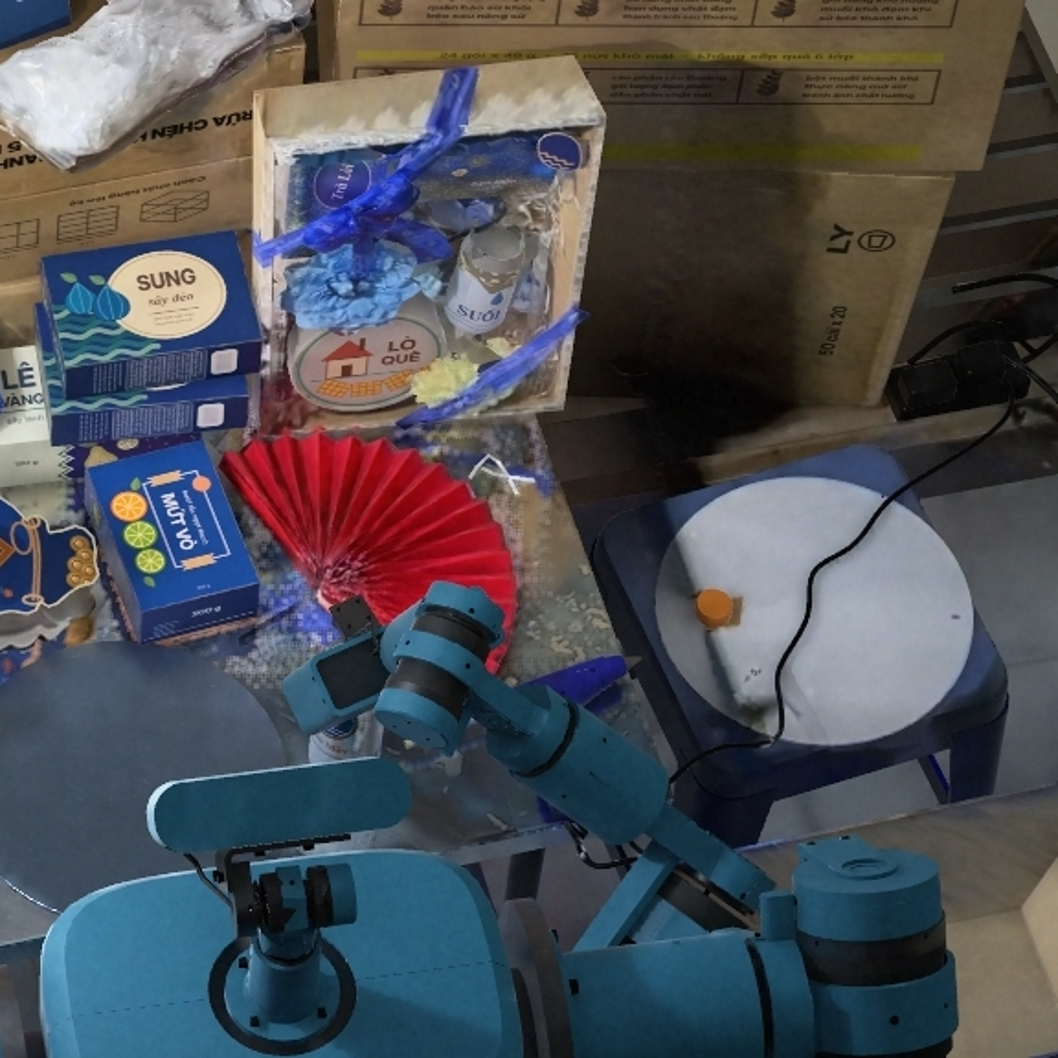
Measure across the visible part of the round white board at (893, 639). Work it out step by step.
Physical size ≈ 12.6 cm
Edge pixels: (812, 611), (964, 664)
Apparent size = √((964 − 812)² + (664 − 611)²) = 161 px
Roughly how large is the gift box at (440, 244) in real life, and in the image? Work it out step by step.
Physical size ≈ 25.8 cm
Edge pixels: (253, 255), (589, 236)
Apparent size = √((589 − 253)² + (255 − 236)²) = 337 px
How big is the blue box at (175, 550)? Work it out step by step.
Physical size ≈ 14.8 cm
Edge pixels: (139, 455), (205, 629)
Apparent size = √((205 − 139)² + (629 − 455)²) = 186 px
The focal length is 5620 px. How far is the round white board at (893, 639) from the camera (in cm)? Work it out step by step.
Distance from the camera = focal length × physical size ÷ apparent size = 5620 × 12.6 ÷ 161 = 439.8 cm
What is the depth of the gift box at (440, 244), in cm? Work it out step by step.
Distance from the camera = focal length × physical size ÷ apparent size = 5620 × 25.8 ÷ 337 = 430.3 cm
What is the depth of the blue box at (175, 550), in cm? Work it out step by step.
Distance from the camera = focal length × physical size ÷ apparent size = 5620 × 14.8 ÷ 186 = 447.2 cm
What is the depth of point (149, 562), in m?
4.269
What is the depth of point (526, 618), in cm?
430.8
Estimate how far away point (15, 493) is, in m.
4.362
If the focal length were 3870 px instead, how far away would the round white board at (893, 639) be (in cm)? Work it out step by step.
Distance from the camera = focal length × physical size ÷ apparent size = 3870 × 12.6 ÷ 161 = 302.9 cm
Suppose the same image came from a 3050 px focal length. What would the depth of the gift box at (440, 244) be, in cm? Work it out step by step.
Distance from the camera = focal length × physical size ÷ apparent size = 3050 × 25.8 ÷ 337 = 233.5 cm
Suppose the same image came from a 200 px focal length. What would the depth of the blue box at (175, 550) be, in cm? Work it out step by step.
Distance from the camera = focal length × physical size ÷ apparent size = 200 × 14.8 ÷ 186 = 15.9 cm
